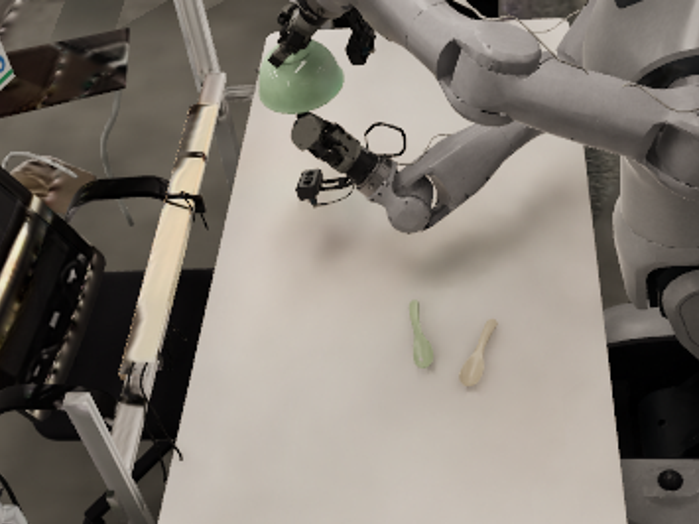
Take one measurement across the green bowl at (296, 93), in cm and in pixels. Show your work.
True size ≈ 14.2 cm
Opposite edges: (260, 84), (342, 70)
Apparent size = √((342 − 260)² + (84 − 70)²) = 83 px
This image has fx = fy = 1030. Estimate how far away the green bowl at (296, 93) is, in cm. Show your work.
Depth = focal length × true size / apparent size = 1030 × 14.2 / 83 = 176.2 cm
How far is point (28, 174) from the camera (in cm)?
279.6
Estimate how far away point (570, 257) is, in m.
1.908
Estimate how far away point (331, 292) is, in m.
1.922
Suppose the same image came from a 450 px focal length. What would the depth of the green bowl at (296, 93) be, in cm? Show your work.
Depth = focal length × true size / apparent size = 450 × 14.2 / 83 = 77.0 cm
